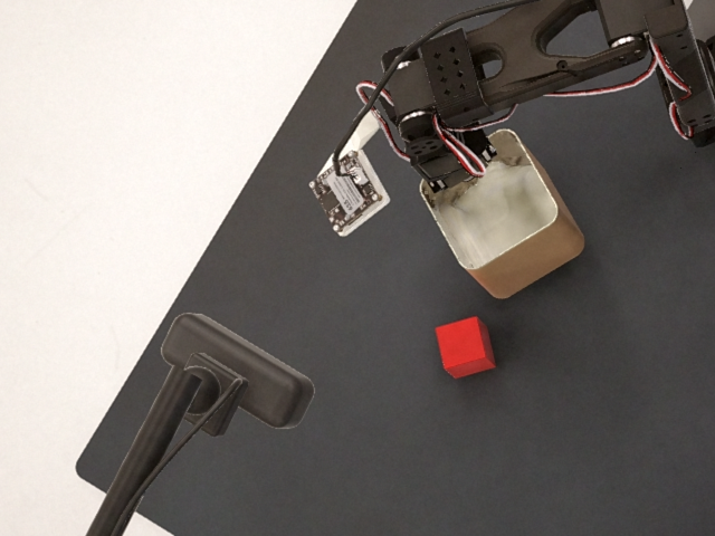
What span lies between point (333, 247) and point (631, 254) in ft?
0.70

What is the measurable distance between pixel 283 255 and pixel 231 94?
130 mm

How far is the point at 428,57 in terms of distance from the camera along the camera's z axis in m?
1.81

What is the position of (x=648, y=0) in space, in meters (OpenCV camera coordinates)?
(0.175, -0.160, 1.782)

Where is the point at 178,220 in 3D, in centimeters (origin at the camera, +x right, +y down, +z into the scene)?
(-12.8, -3.4, 212.5)

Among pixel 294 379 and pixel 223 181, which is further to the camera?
pixel 223 181

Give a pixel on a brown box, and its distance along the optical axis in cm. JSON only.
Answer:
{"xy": [547, 256], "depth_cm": 197.7}

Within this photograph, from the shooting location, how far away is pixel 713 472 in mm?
1968

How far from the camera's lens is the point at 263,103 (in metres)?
2.13

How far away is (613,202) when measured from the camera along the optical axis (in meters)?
2.04

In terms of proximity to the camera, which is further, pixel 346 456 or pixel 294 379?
pixel 346 456

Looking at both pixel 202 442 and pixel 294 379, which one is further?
pixel 202 442

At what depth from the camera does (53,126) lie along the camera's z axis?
2172mm

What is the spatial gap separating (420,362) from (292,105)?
21.7cm

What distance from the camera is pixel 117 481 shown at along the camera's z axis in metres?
1.42

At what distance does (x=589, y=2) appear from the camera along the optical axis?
1.80m

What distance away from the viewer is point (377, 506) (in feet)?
6.65

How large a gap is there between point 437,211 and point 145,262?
25.0 centimetres

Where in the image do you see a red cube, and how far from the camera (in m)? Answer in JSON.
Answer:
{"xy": [463, 346], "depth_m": 2.008}
